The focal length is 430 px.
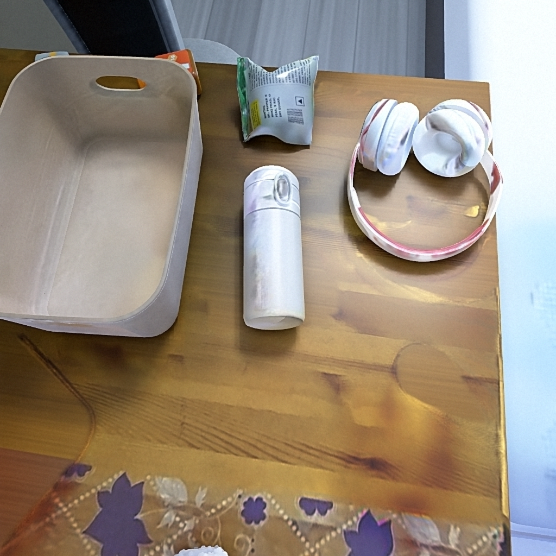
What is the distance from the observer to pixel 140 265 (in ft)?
1.691

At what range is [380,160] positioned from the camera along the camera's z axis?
1.661 ft

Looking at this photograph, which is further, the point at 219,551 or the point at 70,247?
the point at 70,247

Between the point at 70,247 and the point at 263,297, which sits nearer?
the point at 263,297

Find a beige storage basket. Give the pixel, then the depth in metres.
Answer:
[121, 182], 0.555 metres

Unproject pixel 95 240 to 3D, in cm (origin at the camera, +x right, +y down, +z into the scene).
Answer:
(-22.7, -4.6, 52.8)

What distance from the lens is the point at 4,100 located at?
456mm

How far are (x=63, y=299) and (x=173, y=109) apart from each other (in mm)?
268

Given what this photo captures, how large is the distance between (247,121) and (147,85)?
0.427 ft

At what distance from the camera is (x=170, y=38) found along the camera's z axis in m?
0.892

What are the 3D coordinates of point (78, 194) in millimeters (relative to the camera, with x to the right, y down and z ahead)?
(-258, -109, 552)

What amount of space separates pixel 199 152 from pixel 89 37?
20.52 inches

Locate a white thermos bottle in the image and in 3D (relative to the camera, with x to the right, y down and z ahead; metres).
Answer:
(272,292), at (-0.006, 0.015, 0.432)

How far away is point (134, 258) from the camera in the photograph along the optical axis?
20.42 inches

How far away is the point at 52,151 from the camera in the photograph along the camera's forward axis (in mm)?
526

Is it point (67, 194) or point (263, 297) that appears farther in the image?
point (67, 194)

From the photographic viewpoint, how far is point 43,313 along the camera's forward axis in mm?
499

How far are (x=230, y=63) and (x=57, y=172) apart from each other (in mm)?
874

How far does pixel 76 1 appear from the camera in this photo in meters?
0.753
